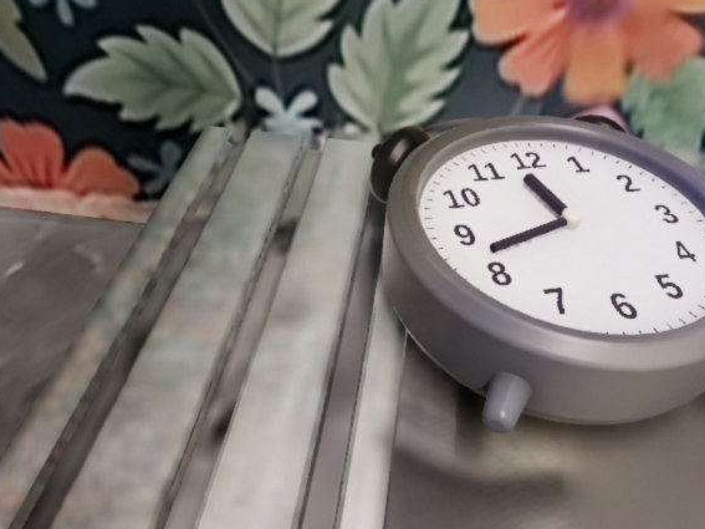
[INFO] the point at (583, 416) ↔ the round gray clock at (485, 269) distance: 42 mm.
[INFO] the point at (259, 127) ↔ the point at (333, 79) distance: 43 mm.
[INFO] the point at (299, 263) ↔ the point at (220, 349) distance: 38 mm.
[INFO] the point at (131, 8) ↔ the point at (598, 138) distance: 187 mm.
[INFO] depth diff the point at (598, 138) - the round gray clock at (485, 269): 39 mm.
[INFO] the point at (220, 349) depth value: 177 mm.
